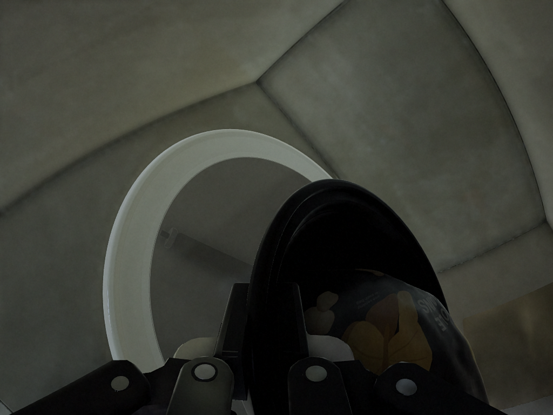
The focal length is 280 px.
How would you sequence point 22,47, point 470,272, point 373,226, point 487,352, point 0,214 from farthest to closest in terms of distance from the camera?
point 470,272, point 487,352, point 373,226, point 0,214, point 22,47

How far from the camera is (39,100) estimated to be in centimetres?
6.5

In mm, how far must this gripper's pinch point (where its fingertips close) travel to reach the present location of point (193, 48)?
127

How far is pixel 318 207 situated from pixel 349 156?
20.0 centimetres

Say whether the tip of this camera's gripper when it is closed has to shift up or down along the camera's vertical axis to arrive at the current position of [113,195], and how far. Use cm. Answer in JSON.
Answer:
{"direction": "up", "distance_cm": 4.1}

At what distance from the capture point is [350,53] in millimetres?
249

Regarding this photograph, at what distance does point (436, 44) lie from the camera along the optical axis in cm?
21.0

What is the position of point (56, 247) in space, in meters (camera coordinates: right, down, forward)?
(-0.101, 0.019, 0.101)

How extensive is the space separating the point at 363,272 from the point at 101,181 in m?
0.15

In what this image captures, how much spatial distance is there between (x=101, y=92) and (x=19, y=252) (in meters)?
0.08

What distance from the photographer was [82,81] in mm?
78

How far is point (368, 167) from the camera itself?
1.019 ft

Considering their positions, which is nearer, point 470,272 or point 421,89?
point 421,89

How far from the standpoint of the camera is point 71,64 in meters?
0.07

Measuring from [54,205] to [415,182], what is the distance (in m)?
0.33

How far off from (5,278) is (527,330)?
1.261 feet

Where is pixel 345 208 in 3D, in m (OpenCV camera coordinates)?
(0.039, 0.001, 0.157)

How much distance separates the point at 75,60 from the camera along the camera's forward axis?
0.07 metres

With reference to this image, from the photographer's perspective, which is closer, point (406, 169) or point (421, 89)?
point (421, 89)

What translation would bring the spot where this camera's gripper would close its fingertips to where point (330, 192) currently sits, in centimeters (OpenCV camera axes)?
(3.1, -4.3, 4.6)

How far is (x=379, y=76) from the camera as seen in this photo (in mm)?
251

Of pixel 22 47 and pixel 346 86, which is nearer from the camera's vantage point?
pixel 22 47

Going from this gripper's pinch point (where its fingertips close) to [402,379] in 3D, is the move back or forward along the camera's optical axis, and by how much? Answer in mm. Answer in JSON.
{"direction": "back", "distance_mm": 50}

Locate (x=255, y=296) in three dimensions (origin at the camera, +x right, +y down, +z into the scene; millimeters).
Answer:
(-6, 26, 78)

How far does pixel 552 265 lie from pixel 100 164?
1.365ft

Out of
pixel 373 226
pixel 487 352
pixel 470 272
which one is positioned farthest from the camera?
pixel 470 272

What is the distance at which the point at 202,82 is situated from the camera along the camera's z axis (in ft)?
0.59
